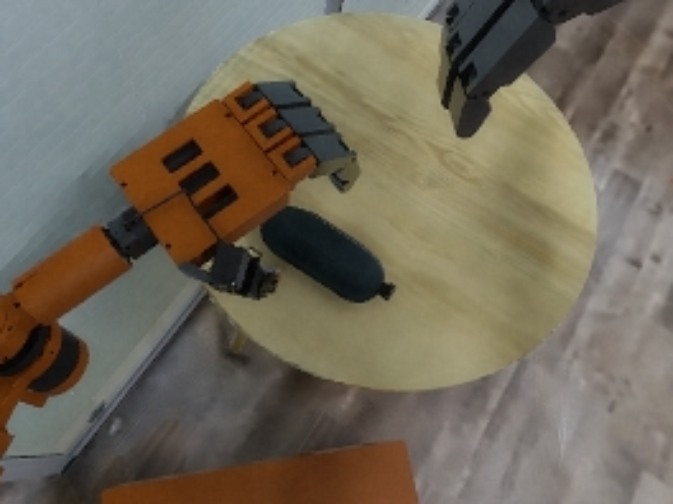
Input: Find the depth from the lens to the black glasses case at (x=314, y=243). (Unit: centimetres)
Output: Roughly 56.6cm from the viewpoint.
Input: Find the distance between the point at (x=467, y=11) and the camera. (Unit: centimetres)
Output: The camera is 37.2cm from the point at (x=467, y=11).
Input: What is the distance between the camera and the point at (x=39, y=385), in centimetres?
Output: I'd say 42.2cm.
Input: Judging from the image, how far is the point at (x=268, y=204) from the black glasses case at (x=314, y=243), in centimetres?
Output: I get 15.0cm.
